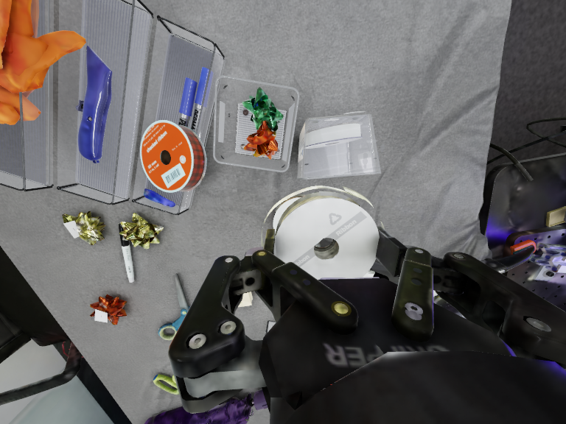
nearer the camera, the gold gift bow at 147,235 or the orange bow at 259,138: The orange bow
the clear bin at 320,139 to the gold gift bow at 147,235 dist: 33.4 cm
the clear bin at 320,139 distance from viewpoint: 23.1 cm
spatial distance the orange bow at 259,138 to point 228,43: 15.1 cm
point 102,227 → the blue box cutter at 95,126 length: 19.1 cm
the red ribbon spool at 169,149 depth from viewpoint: 26.2 cm
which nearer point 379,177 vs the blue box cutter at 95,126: The blue box cutter at 95,126
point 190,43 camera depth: 27.0 cm
